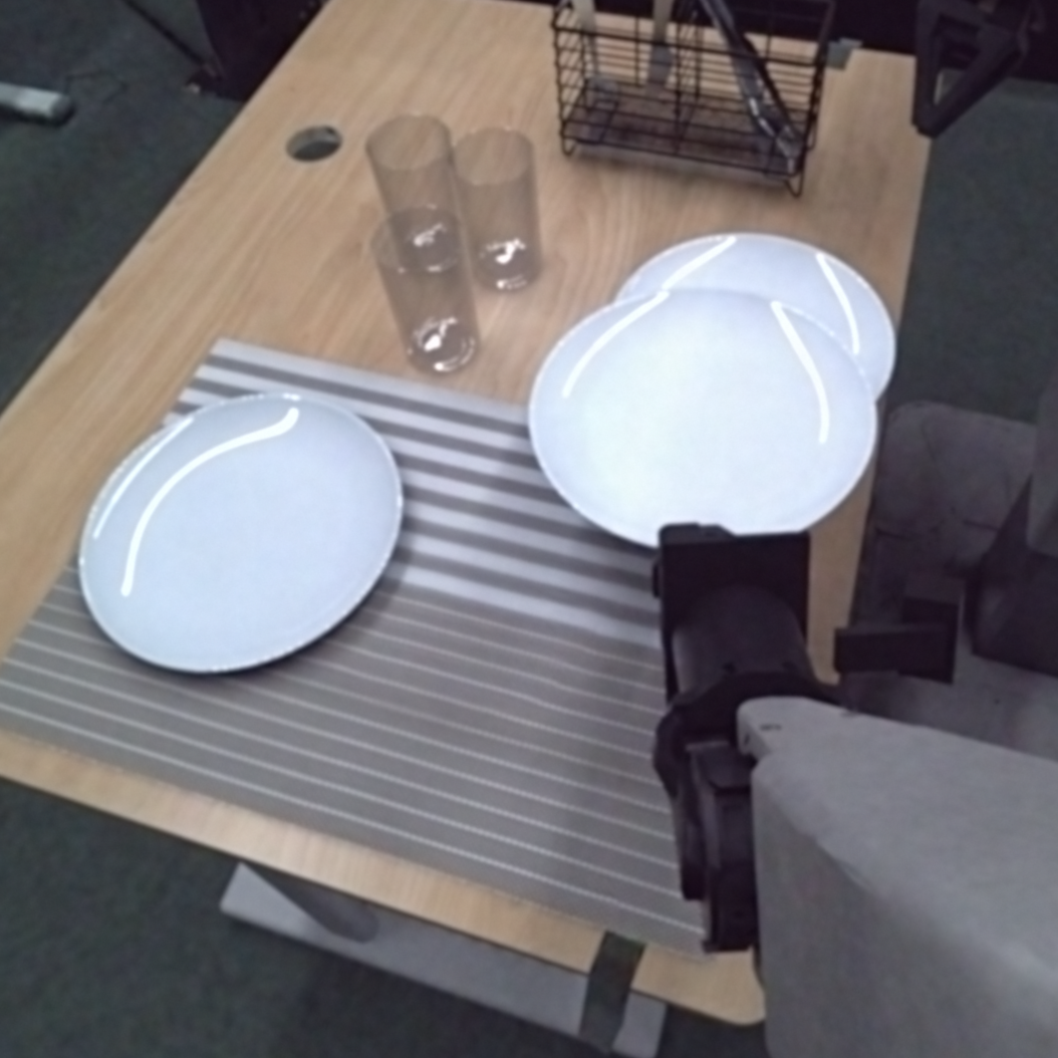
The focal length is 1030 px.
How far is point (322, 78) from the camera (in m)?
0.954
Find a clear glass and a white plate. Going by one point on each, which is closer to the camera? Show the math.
Clear glass: pixel (509, 233), depth ≈ 73.2 cm
White plate: pixel (692, 390), depth ≈ 62.4 cm
Compare the depths: 62.4 < 73.2
Closer: white plate
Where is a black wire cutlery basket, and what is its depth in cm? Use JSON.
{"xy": [594, 118], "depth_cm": 85.2}
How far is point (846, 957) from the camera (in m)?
0.237
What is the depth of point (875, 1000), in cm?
22.6
